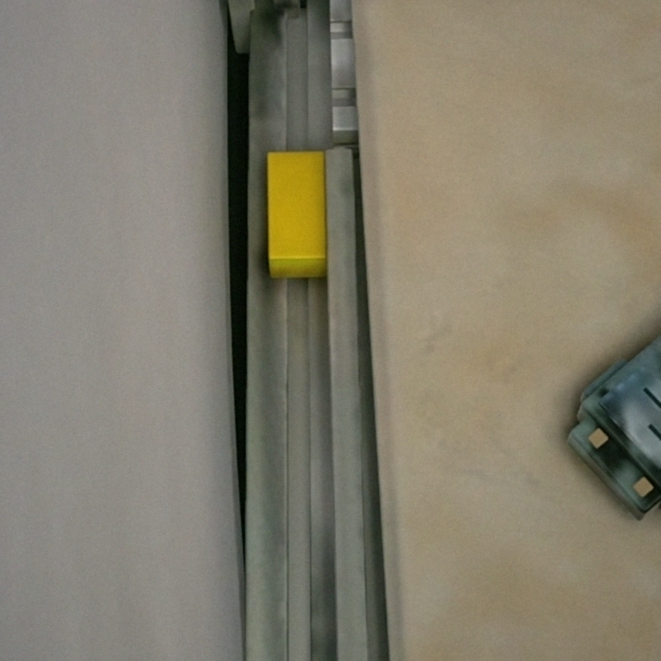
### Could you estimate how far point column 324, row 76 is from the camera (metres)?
approx. 0.624m

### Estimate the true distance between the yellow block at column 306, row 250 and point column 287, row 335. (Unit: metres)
approx. 0.036m

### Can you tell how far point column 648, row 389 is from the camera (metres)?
approx. 0.518m

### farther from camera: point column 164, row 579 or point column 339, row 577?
point column 339, row 577

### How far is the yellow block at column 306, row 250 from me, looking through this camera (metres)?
approx. 0.574m

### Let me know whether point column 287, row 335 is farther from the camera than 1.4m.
no

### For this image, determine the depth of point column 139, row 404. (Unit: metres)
approx. 0.371m

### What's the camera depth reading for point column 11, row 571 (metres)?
approx. 0.233m

